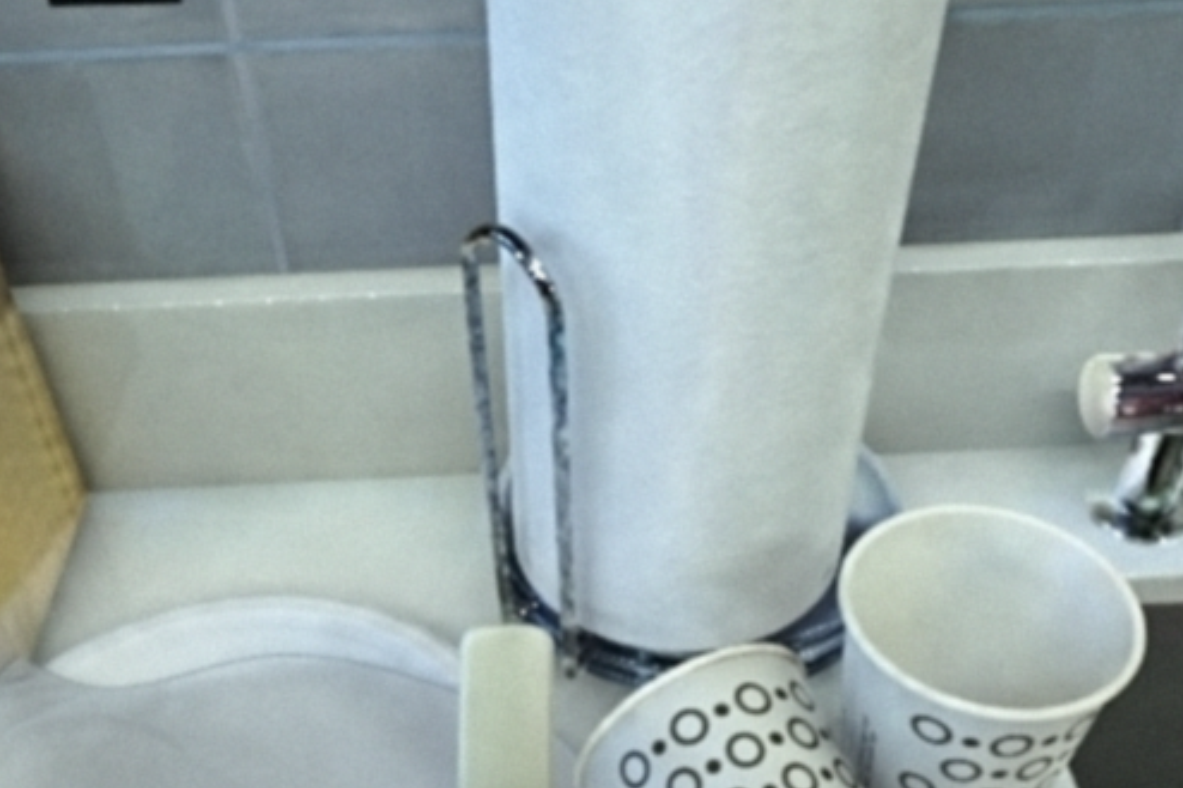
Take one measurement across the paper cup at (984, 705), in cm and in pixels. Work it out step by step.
Physical size ≈ 8.3 cm
Endpoints: (840, 608), (1067, 761)
Size in pixels = sqrt((1067 - 840)^2 + (761 - 608)^2) = 274 px
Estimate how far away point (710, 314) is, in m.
0.363
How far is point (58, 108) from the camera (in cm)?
49.7
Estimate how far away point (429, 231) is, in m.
0.540
